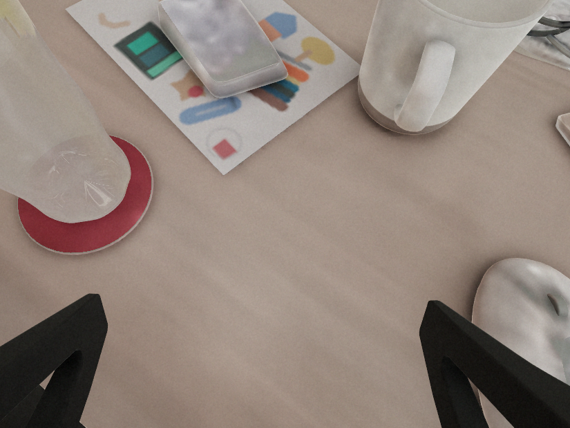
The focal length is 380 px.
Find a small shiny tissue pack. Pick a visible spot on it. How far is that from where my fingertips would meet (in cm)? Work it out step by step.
Where the fingertips would meet: at (265, 313), depth ≈ 11.1 cm
Small shiny tissue pack: at (212, 36), depth ≈ 29.3 cm
Forward = object depth - fingertip depth = 29.3 - 11.1 = 18.2 cm
Right of the fingertips ≈ -4.9 cm
Down from the fingertips ≈ -16.1 cm
Total distance = √(forward² + right² + down²) = √(18.2² + (-4.9)² + (-16.1)²) = 24.8 cm
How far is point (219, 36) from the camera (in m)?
0.29
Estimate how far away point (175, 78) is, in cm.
30.0
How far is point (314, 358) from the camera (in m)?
0.23
